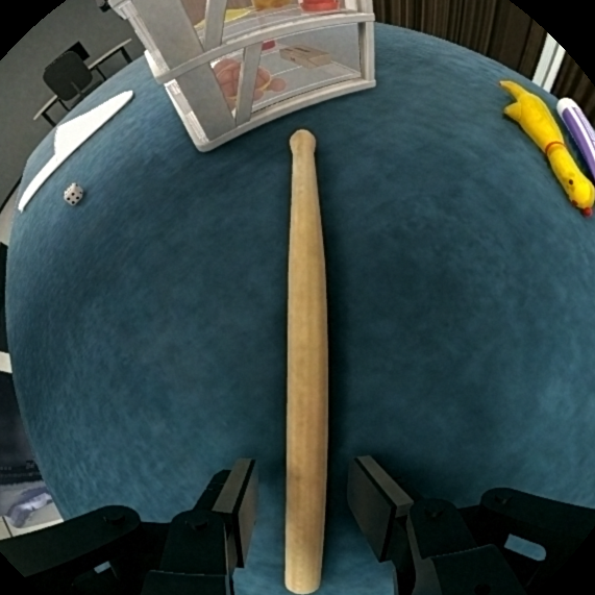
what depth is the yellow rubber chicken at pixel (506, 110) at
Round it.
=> Roughly 13 centimeters.
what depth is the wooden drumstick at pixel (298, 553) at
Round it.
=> Roughly 6 centimeters.
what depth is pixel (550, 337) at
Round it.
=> Roughly 9 centimeters.
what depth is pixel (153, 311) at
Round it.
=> Roughly 12 centimeters.
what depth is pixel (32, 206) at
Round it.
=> Roughly 23 centimeters.
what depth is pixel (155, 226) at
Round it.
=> Roughly 14 centimeters.
